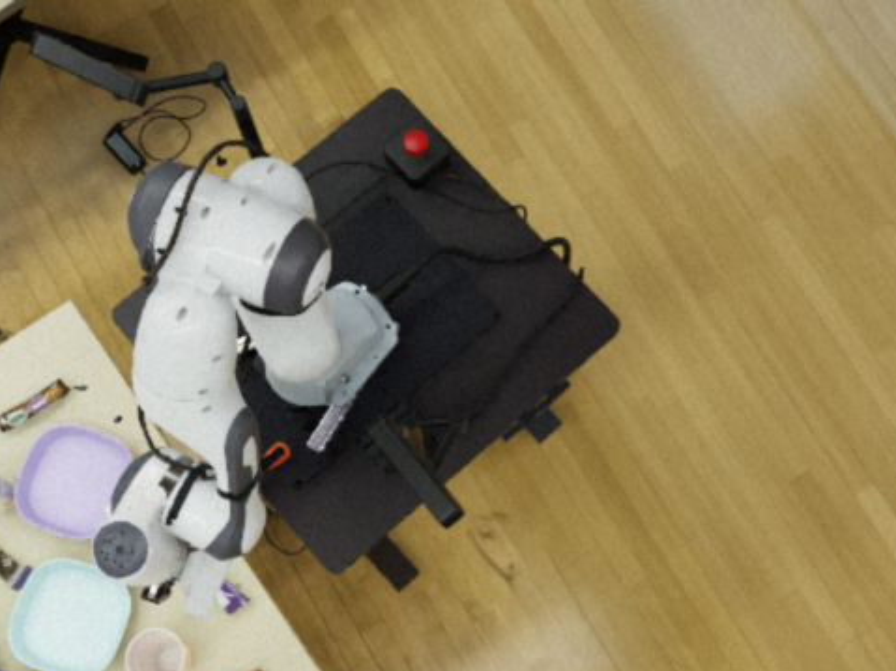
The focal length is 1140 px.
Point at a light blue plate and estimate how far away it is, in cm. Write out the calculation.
Location: (72, 640)
Edge pixels: (16, 601), (123, 637)
Size in the image = sqrt((123 - 16)^2 + (637 - 601)^2) = 113 px
Real size: about 18.8 cm
Distance from the camera = focal length * real size / size in the image = 1140 * 18.8 / 113 = 189.7 cm
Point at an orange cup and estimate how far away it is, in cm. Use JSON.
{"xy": [156, 664], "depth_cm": 188.3}
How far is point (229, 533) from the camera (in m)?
1.41
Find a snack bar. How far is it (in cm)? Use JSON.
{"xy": [38, 402], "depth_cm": 194.4}
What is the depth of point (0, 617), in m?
1.90
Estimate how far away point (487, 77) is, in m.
2.90
